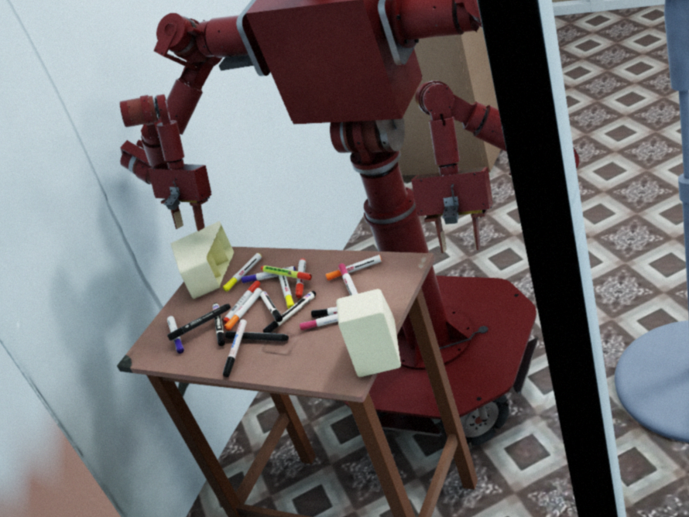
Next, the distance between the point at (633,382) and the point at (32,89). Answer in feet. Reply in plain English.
My estimate is 5.8 feet.
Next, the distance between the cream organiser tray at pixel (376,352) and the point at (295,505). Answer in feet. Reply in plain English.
My estimate is 3.3 feet.
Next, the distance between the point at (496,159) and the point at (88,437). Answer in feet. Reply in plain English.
My estimate is 6.9 feet.
